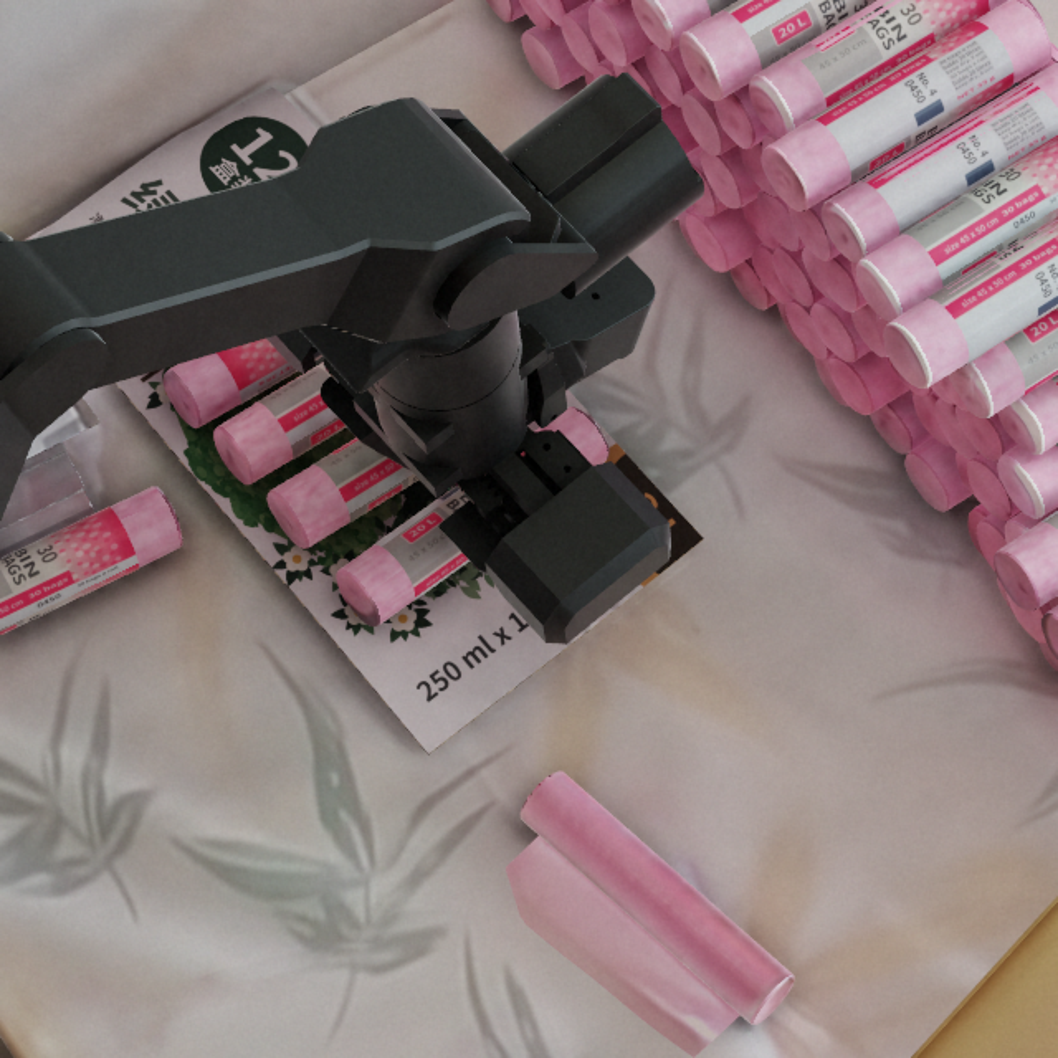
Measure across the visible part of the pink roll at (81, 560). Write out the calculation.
Real size ~ 2.7 cm
Opposite edges: (65, 527), (95, 589)
Size in pixels = sqrt((95 - 65)**2 + (589 - 527)**2) = 69 px
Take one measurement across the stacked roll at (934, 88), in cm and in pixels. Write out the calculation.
Real size ~ 12.4 cm
Opposite edges: (772, 186), (1043, 23)
Size in pixels = sqrt((1043 - 772)**2 + (186 - 23)**2) = 316 px
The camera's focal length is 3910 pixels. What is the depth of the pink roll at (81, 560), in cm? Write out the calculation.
Distance = focal length * real size / size in pixels = 3910 * 2.7 / 69 = 153.0 cm
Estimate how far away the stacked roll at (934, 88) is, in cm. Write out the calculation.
Distance = focal length * real size / size in pixels = 3910 * 12.4 / 316 = 153.4 cm
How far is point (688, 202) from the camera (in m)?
1.394
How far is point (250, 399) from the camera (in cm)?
159.0
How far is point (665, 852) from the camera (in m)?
1.520
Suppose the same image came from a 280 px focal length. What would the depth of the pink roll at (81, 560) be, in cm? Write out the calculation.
Distance = focal length * real size / size in pixels = 280 * 2.7 / 69 = 11.0 cm
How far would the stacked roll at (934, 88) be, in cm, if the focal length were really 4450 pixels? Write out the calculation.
Distance = focal length * real size / size in pixels = 4450 * 12.4 / 316 = 174.6 cm
